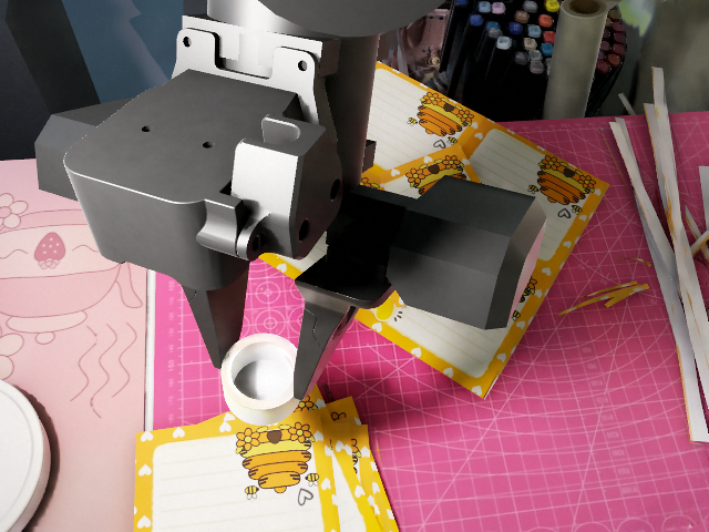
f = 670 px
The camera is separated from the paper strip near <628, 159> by 46.6 cm.
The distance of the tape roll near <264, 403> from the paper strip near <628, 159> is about 32.5 cm.
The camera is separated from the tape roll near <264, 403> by 27.3 cm.
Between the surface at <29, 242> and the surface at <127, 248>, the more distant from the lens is the surface at <29, 242>.
